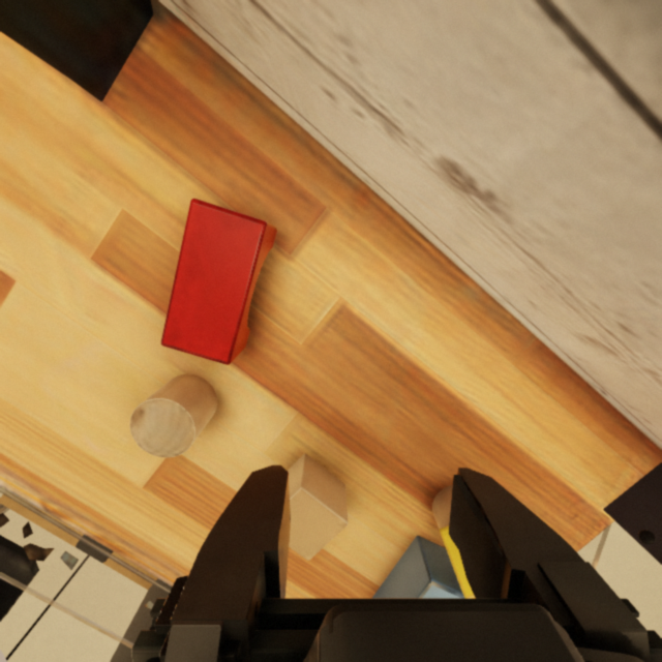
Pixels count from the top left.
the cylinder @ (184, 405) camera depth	0.145 m.
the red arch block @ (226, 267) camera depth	0.131 m.
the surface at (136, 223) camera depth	0.156 m.
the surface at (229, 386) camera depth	0.174 m.
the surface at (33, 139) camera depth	0.147 m.
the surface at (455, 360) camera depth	0.171 m.
